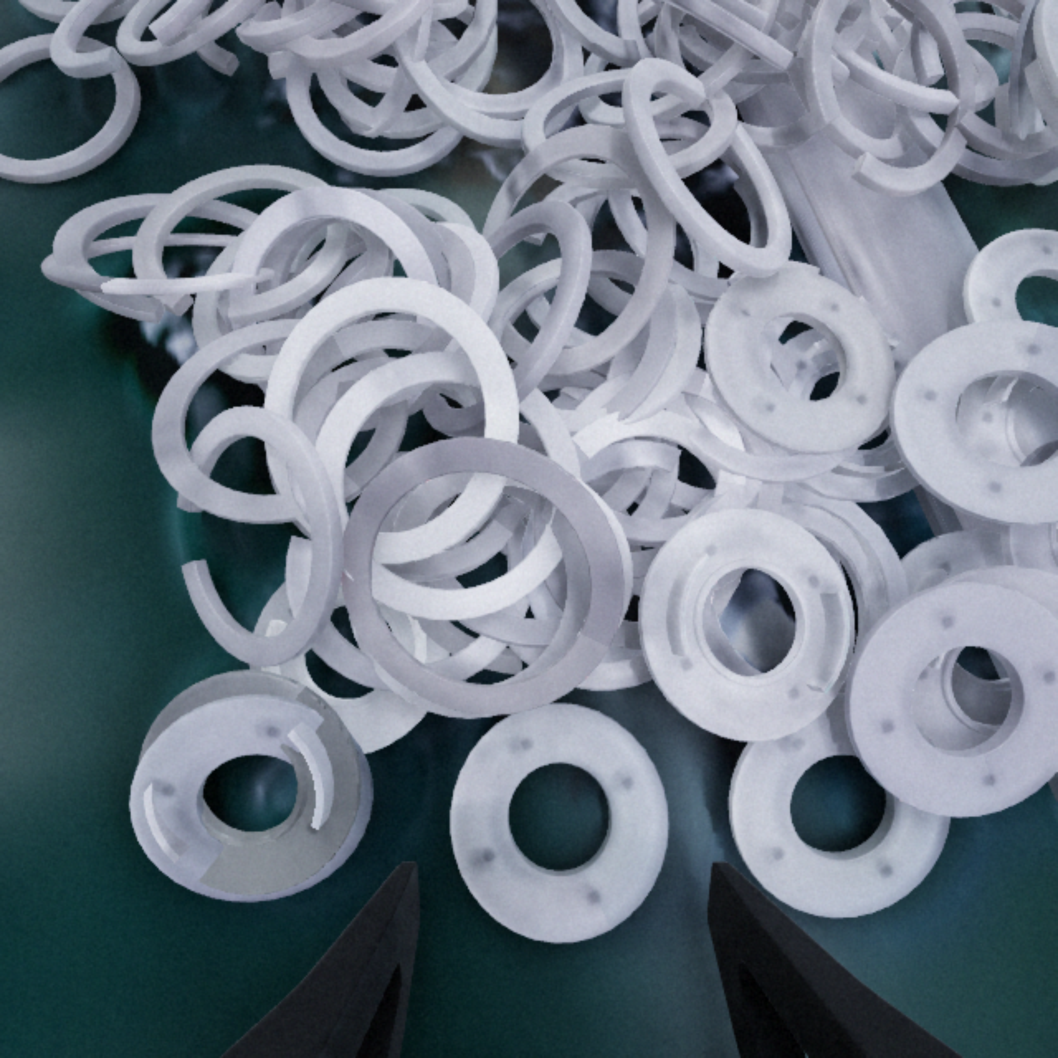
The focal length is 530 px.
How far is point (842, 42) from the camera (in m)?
0.14
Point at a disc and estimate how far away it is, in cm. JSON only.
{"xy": [483, 792], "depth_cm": 11.1}
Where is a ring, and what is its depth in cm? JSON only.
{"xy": [395, 655], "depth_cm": 9.9}
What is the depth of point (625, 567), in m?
0.10
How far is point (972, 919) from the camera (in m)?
0.11
